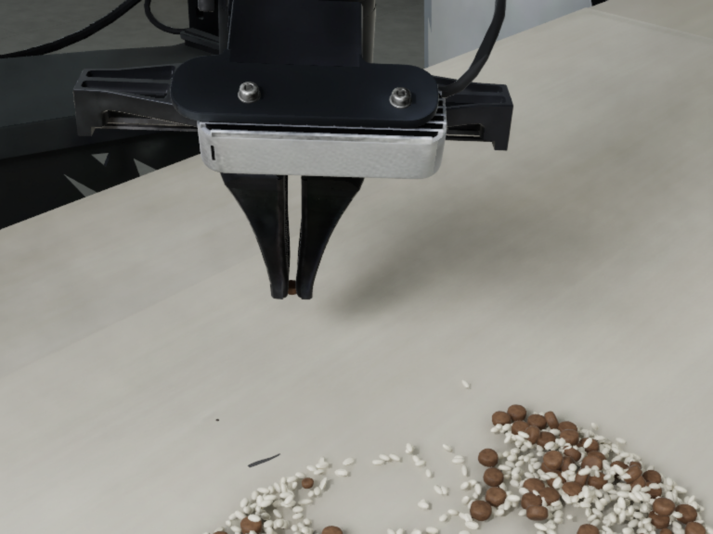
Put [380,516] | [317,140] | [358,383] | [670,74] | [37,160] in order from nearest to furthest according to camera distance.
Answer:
[317,140], [380,516], [358,383], [37,160], [670,74]

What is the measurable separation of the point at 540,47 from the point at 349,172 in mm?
558

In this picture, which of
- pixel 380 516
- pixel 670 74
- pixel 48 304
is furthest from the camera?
pixel 670 74

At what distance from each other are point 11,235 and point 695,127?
44.4 cm

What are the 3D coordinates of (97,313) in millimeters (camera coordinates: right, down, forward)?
(-118, 21, 478)

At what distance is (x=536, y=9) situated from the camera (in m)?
1.524

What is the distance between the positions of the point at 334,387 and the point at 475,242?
0.150 m

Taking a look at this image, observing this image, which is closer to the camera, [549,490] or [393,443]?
[549,490]

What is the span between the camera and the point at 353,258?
53.2 cm

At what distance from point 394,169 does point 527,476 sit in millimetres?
138

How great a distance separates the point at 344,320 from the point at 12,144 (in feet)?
0.775

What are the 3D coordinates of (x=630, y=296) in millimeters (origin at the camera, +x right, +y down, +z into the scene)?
(133, 14, 510)

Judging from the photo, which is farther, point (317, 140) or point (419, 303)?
point (419, 303)

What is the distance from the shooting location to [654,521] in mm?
370

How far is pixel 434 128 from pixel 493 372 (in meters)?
0.167

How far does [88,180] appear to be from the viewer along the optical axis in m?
0.626

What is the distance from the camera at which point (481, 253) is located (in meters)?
0.541

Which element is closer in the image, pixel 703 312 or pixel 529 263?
pixel 703 312

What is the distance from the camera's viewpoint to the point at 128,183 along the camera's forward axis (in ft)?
1.955

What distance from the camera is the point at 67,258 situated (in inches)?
20.47

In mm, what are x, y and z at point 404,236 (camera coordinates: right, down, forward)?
(25, -16, 553)

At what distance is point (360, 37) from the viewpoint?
1.079 ft

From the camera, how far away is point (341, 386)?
0.437 m
